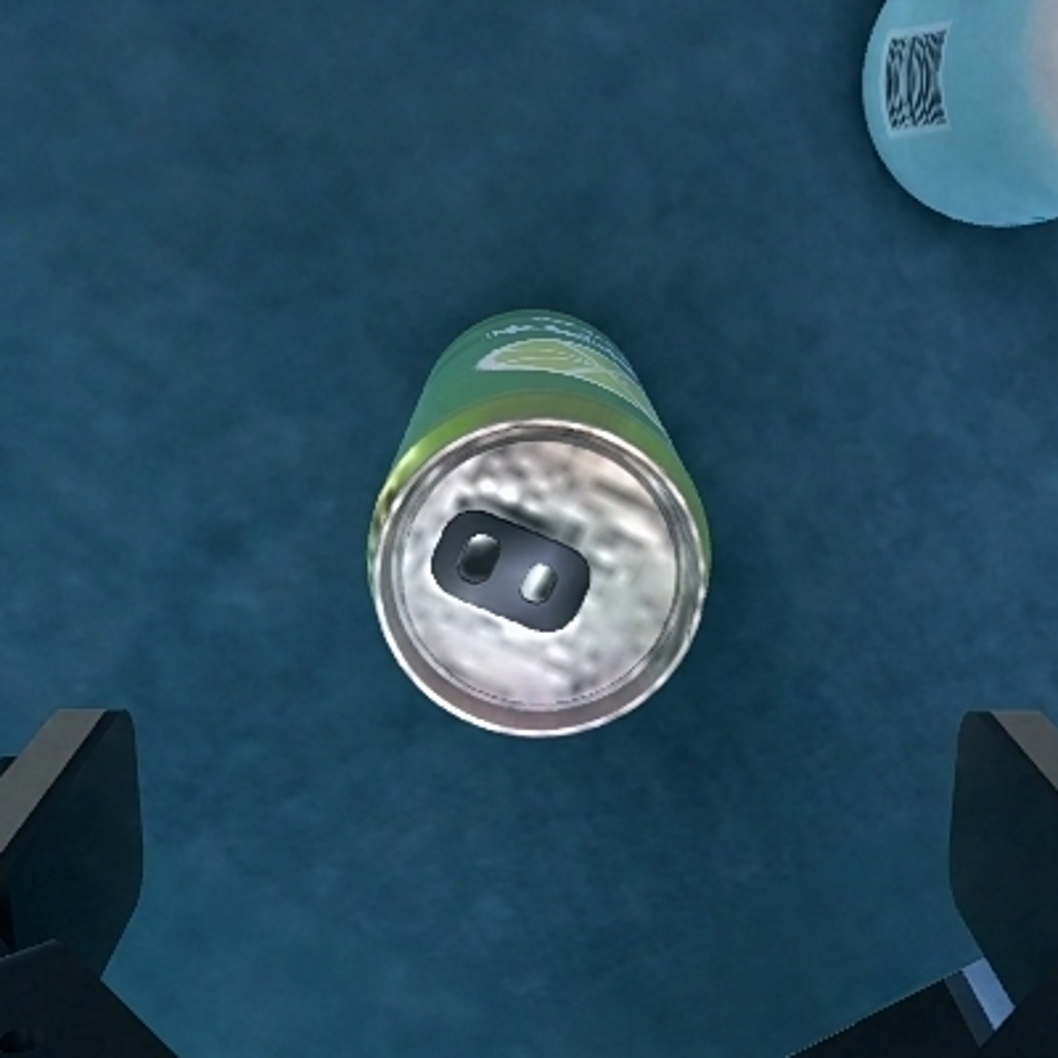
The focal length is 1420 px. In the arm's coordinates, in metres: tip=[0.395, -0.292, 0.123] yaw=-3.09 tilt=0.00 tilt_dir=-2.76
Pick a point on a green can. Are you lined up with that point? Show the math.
Green can: pixel (580, 591)
Spot straight below the gripper: (534, 576)
Gap right in the picture ≈ 0.008 m
Gap up in the picture ≈ -0.002 m
Picture right, in the arm's axes = (cos(yaw), sin(yaw)) = (cos(-3.09), sin(-3.09)) = (-0.999, -0.052)
Picture up, in the arm's axes = (-sin(yaw), cos(yaw)) = (0.052, -0.999)
Move = gap right × picture right + gap up × picture up = 0.008 × (-0.999, -0.052) + (-0.002) × (0.052, -0.999) = (-0.008, 0.002) m
Goal = tip + move = (0.395, -0.292) + (-0.008, 0.002) = (0.387, -0.290) m
Length of the move = √((-0.008)² + 0.002²) = 0.008 m
Lined up (within 0.02 m)? 0.008 < 0.02, so yes
